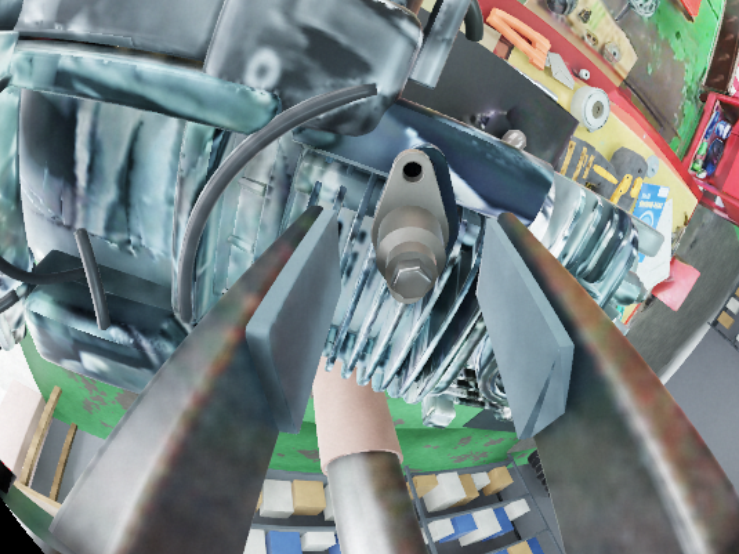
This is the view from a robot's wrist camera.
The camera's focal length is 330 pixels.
| the cam chain tensioner est. width | 2.1 centimetres |
| the orange pliers at (x=496, y=20) → the thick grey ring at (x=597, y=100) length | 22.1 centimetres |
| the orange pliers camera depth | 37.9 centimetres |
| the thick grey ring depth value | 45.8 centimetres |
